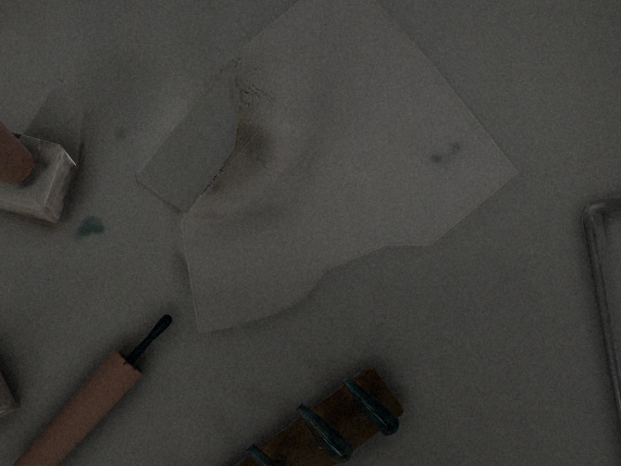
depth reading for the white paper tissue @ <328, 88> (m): 0.352
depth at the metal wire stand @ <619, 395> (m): 0.334
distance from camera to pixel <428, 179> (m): 0.348
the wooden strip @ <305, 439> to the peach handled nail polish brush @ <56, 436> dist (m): 0.100
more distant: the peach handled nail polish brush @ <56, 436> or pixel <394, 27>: pixel <394, 27>
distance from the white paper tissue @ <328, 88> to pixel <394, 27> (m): 0.042
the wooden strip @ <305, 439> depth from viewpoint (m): 0.316
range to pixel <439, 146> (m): 0.351
